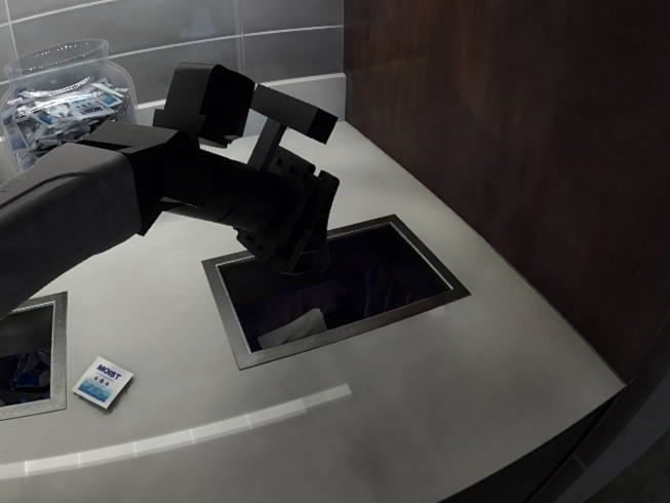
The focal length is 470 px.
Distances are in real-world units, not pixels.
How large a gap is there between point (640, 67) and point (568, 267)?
0.24m

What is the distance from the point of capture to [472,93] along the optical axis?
0.59 metres

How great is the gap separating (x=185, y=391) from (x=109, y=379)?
80mm

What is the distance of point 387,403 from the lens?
0.43 meters

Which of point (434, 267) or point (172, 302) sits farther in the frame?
point (434, 267)

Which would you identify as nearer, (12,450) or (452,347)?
(12,450)

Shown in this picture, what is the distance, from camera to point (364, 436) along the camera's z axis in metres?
0.41

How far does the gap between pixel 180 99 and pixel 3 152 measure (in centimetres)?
60.4

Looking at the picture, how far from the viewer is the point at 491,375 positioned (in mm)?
463

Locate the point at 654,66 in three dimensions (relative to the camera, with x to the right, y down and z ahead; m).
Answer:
(0.296, -0.158, 0.338)

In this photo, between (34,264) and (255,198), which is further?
(255,198)

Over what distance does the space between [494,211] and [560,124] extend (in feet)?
0.56

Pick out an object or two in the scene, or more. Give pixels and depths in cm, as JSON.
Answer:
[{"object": "blue white wipe packet", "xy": [103, 379], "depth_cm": 42.2}]

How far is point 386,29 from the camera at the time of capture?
72.5 cm

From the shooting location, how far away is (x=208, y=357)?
46.6cm

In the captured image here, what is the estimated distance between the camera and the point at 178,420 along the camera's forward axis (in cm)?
40.3

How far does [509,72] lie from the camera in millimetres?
514

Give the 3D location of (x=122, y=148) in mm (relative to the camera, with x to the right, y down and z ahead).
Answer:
(-130, -64, 263)
